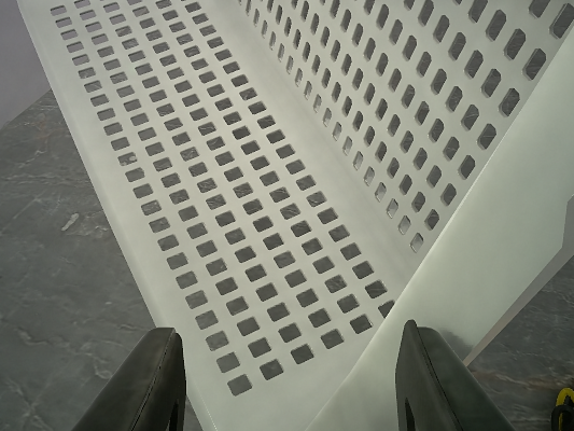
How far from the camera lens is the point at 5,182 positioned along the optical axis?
520 mm

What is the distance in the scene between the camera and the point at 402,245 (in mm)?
282

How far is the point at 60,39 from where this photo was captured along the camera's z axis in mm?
357

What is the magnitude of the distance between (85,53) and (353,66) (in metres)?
0.16

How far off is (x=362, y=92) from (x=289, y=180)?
0.06 metres

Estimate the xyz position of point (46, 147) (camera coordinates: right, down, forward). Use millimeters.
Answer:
(-199, -57, 541)

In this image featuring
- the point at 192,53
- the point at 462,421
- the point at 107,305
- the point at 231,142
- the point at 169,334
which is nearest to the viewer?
the point at 462,421

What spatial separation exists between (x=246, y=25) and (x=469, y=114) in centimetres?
16.6

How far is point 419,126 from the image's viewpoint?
25.2 centimetres

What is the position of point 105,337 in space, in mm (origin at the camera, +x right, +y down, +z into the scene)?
(-106, 71, 382)

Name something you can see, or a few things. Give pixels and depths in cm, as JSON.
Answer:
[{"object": "white plastic basket", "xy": [523, 193], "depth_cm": 8.7}]

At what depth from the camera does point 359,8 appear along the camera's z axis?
0.27 meters

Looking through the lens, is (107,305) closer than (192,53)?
Yes

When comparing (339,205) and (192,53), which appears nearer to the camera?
(339,205)

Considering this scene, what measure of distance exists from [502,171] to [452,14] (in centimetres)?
15.0

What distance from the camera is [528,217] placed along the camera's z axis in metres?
0.09

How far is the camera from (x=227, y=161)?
46.6cm

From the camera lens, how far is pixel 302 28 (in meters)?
0.31
